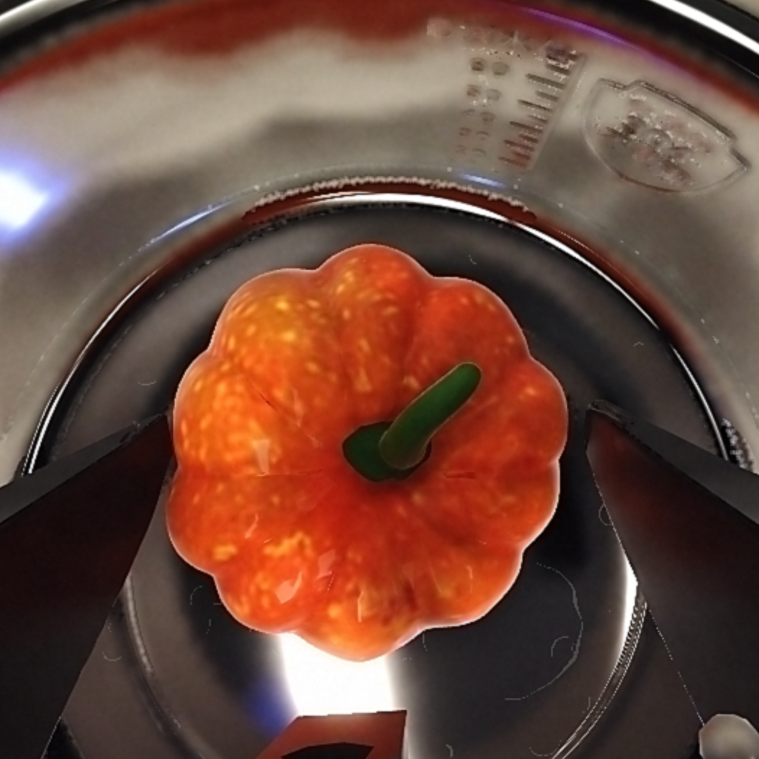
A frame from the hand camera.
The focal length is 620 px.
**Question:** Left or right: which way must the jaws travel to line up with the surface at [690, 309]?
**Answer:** Right, no doubt.

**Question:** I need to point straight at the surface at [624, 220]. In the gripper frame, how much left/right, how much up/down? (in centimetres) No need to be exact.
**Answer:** Shift 6 centimetres right and 4 centimetres up.

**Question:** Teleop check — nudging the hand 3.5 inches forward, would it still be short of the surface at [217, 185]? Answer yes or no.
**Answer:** No

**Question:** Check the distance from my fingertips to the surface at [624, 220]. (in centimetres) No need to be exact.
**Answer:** That's about 7 centimetres.

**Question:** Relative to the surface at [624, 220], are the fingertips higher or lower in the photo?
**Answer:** The fingertips are lower in the photo.

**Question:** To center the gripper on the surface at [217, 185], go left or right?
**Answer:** Pretty sure it's left.

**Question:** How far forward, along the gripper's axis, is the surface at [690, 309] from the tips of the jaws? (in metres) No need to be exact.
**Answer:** 0.03 metres forward.

